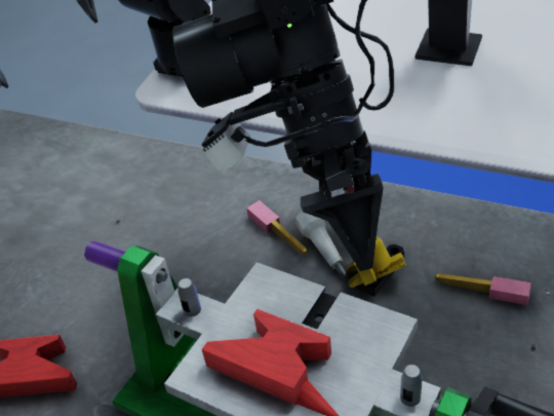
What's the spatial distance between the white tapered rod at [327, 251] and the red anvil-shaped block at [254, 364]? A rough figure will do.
About 20 centimeters.
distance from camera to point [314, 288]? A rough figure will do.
About 48 centimeters.
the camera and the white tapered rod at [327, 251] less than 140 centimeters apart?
Yes.
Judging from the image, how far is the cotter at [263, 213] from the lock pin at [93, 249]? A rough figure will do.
About 20 centimeters.
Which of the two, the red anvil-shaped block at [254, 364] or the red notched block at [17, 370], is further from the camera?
The red notched block.
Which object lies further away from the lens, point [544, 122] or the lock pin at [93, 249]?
Point [544, 122].
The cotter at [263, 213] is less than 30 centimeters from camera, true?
No.
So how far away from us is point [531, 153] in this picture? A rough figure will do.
About 67 centimeters.
